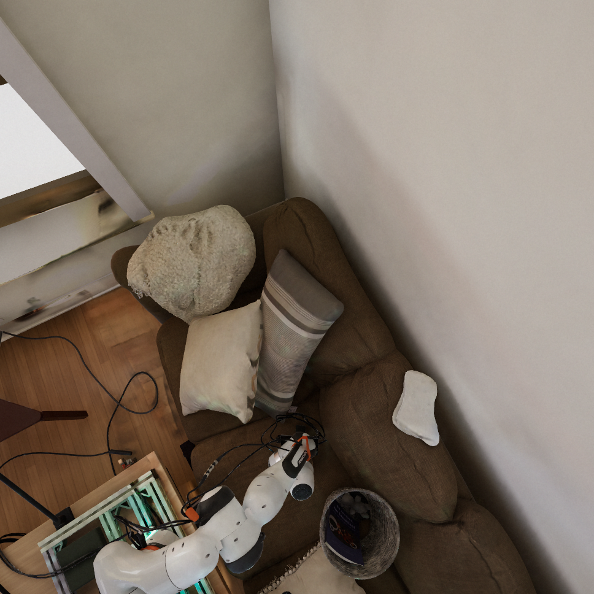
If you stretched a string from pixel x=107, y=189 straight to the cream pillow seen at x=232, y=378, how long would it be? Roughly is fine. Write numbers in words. Eighty-nine centimetres
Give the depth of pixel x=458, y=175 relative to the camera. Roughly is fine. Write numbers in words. Eighty-five centimetres
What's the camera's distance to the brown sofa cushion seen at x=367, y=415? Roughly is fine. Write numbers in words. One hundred fifty-four centimetres
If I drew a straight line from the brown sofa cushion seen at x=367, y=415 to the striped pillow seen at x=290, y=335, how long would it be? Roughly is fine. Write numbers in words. Thirty-eight centimetres
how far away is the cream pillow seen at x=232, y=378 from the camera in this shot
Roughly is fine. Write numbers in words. One hundred sixty centimetres
